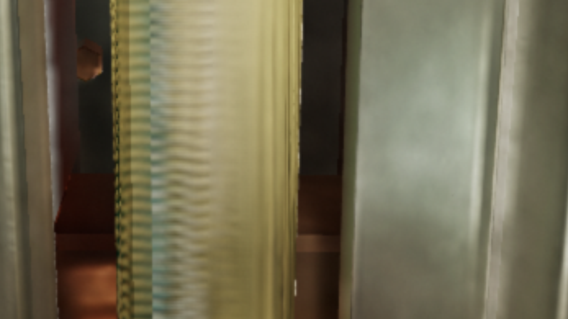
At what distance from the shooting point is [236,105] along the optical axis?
0.453ft

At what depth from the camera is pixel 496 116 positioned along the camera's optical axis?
408 mm

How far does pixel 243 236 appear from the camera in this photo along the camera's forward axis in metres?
0.14

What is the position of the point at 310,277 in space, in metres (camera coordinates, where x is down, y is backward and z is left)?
(0.046, -0.489, -0.010)

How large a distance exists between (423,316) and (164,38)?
12.00 inches

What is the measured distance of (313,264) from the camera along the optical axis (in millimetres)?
488

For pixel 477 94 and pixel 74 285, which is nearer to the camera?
pixel 477 94

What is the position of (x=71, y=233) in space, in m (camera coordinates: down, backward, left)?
(0.029, -0.483, 0.083)

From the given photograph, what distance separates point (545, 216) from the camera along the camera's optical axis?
40.7 centimetres

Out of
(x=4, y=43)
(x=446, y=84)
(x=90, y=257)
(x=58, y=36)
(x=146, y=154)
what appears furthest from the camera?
(x=58, y=36)

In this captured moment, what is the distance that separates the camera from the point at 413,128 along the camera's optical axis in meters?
0.41

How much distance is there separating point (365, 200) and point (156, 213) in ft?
0.90

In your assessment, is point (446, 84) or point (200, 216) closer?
point (200, 216)

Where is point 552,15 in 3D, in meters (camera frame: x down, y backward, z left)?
(-0.044, -0.391, -0.082)

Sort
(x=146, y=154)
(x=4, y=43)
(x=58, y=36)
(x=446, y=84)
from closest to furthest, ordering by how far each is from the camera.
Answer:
(x=146, y=154), (x=4, y=43), (x=446, y=84), (x=58, y=36)

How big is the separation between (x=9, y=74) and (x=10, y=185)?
3.6 cm

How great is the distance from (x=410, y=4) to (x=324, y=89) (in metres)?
0.30

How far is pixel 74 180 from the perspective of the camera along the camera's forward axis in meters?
0.55

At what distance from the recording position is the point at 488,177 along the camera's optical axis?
0.41 meters

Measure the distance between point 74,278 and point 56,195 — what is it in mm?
42

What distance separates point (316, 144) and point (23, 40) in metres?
0.34

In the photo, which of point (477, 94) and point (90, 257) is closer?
point (477, 94)

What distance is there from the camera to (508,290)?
0.42m
